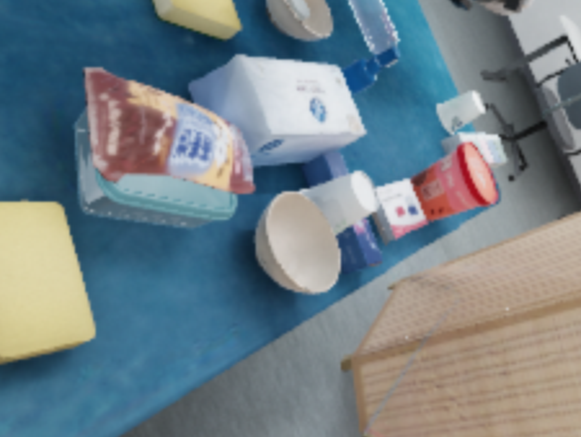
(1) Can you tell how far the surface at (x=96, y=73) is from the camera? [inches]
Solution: 19.4
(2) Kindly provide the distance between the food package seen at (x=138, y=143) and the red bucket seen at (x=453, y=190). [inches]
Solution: 24.1
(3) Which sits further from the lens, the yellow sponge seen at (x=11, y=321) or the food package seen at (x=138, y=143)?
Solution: food package
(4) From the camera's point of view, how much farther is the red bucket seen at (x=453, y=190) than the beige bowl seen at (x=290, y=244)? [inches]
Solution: 10.3
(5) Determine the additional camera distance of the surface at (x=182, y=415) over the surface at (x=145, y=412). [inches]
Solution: 35.5
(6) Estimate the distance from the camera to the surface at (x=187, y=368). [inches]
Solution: 20.6
